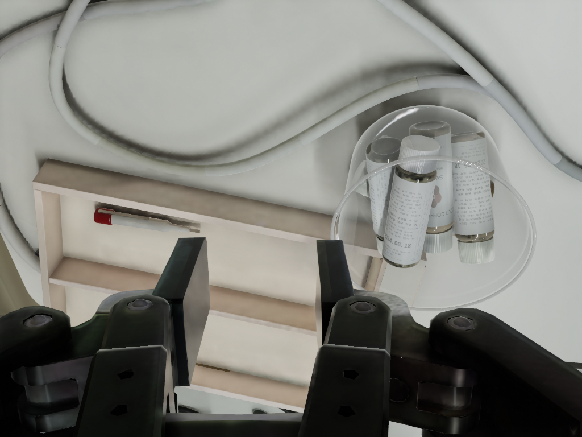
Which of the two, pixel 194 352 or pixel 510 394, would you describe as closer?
pixel 510 394

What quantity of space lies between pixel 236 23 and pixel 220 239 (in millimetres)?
171

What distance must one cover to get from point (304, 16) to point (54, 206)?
0.778 feet

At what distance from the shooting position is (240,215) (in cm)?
44.2

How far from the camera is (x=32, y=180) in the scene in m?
0.478

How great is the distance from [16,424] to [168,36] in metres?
0.299

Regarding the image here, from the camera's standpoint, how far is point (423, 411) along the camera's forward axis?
0.400 ft

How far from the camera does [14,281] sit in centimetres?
171.9

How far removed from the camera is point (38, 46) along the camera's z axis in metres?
0.403

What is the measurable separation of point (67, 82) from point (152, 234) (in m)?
0.129

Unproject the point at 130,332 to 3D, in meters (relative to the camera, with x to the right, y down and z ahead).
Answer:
(-0.029, 0.021, 0.116)

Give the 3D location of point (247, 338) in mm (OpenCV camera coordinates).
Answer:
(-36, 101, 534)

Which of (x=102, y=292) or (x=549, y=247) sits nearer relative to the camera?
(x=549, y=247)

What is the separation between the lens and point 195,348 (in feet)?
0.490

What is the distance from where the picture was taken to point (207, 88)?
1.325 feet

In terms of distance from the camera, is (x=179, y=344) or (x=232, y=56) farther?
(x=232, y=56)

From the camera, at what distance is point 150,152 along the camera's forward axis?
1.458 feet
